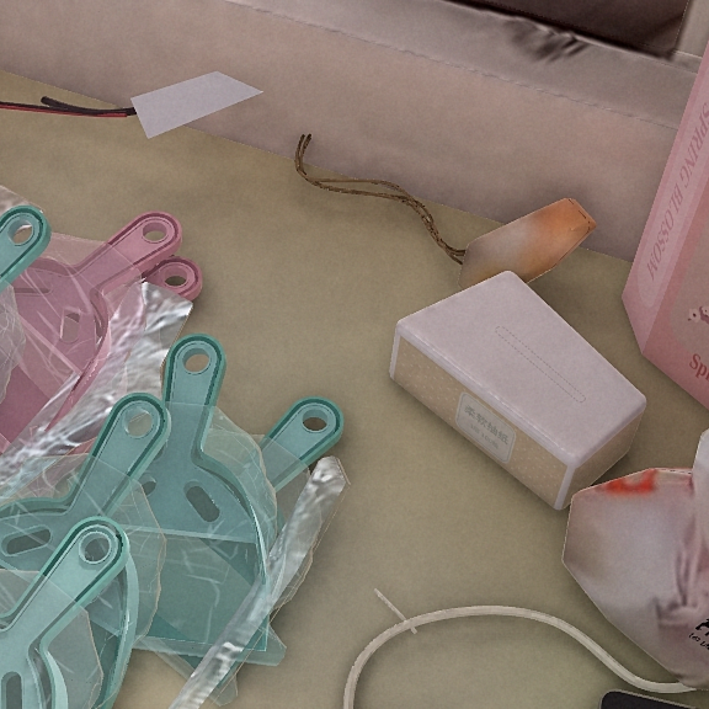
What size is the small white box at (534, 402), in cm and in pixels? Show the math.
Real size ≈ 15.4 cm
Endpoints: (431, 305), (606, 470)
Apparent size = √((606 − 431)² + (470 − 305)²) = 241 px
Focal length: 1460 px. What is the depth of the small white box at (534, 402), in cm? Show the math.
Distance from the camera = focal length × real size ÷ apparent size = 1460 × 15.4 ÷ 241 = 93.3 cm
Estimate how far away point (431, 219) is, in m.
1.046
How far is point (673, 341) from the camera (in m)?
0.976
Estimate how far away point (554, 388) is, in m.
0.915
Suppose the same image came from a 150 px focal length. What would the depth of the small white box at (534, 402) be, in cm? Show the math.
Distance from the camera = focal length × real size ÷ apparent size = 150 × 15.4 ÷ 241 = 9.6 cm
